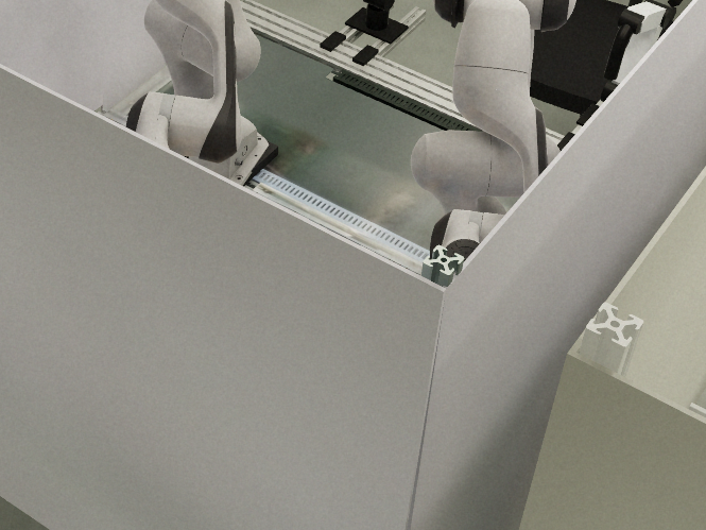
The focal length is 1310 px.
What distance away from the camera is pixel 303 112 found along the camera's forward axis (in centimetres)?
287.0

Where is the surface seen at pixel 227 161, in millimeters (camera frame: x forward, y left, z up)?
(2614, 251, 206)

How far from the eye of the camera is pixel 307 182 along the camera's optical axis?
2.710 metres

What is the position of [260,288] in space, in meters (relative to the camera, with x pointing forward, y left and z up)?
(1.418, 0.100, -0.025)

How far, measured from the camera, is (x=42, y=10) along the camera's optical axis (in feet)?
8.278

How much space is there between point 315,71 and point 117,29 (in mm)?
470

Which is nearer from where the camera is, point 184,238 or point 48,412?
point 184,238

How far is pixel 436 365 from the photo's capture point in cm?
134.5

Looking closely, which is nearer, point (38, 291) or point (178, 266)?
point (178, 266)

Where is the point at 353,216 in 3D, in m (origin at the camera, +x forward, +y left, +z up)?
(2.646, 0.000, 0.099)

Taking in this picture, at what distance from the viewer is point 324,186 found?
2.704 meters

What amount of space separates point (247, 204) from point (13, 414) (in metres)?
0.820

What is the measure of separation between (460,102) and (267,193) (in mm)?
808

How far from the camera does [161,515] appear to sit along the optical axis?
1896 millimetres

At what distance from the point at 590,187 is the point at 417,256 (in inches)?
39.82

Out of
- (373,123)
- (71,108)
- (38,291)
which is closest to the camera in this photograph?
(71,108)

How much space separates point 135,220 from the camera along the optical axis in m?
1.478

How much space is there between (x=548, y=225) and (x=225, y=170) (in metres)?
1.243

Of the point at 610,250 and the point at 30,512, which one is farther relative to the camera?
the point at 30,512

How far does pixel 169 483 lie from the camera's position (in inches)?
71.73

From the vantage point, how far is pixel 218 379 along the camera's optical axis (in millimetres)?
1581

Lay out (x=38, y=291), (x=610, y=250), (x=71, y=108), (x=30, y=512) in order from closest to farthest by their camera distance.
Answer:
1. (x=71, y=108)
2. (x=38, y=291)
3. (x=610, y=250)
4. (x=30, y=512)

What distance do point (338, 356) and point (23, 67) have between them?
1392 mm
